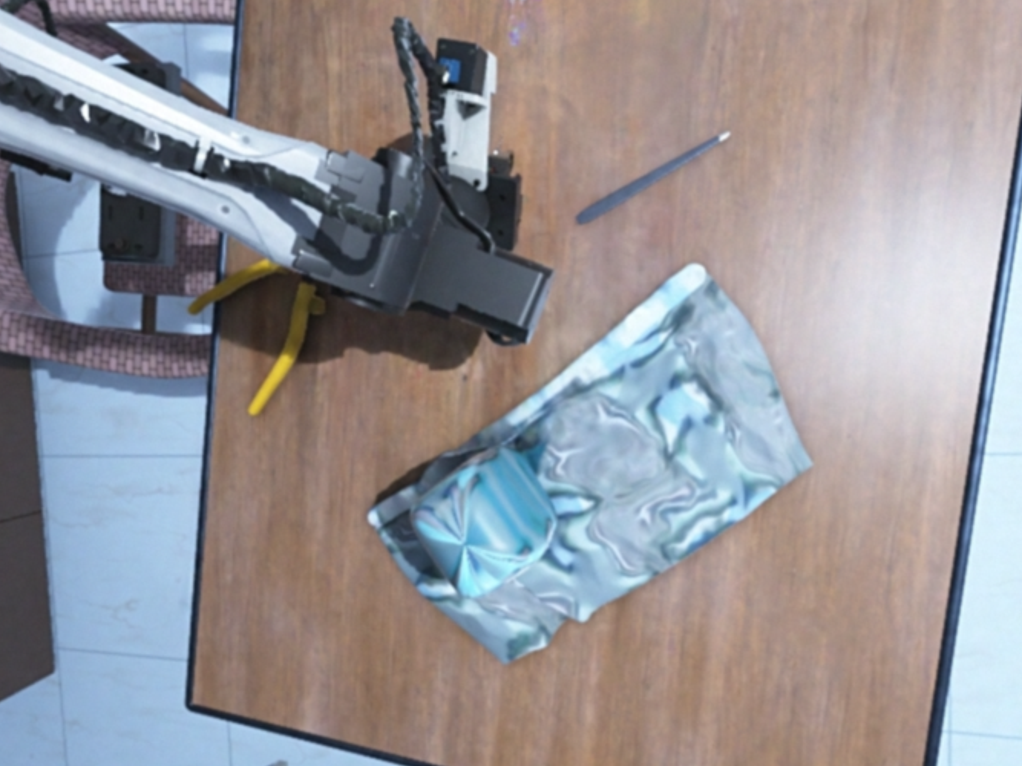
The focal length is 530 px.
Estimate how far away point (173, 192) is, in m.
0.236
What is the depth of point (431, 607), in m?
0.546
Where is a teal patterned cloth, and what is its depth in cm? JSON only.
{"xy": [540, 491], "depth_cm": 48.1}
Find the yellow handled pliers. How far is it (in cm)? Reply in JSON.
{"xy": [307, 304], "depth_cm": 53.8}
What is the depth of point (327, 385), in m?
0.557
